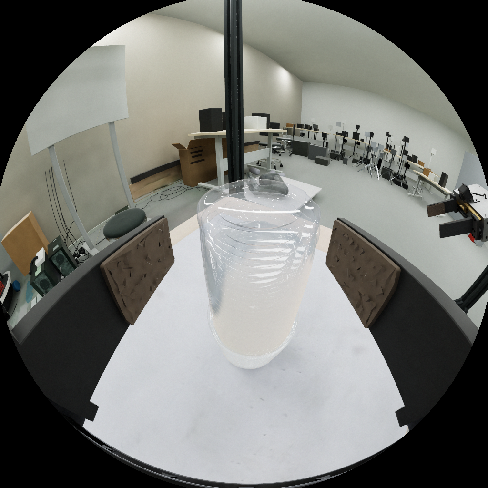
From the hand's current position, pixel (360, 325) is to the right.
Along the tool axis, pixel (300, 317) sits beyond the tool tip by 8 centimetres.
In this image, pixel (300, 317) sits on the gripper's right.
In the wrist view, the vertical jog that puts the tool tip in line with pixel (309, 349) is 16 centimetres down.
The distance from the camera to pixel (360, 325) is 19 centimetres.
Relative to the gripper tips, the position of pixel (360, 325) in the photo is lower.
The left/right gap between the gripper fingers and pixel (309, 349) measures 8 centimetres to the right.
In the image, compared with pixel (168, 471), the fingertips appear higher.
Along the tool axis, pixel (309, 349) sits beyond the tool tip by 3 centimetres.
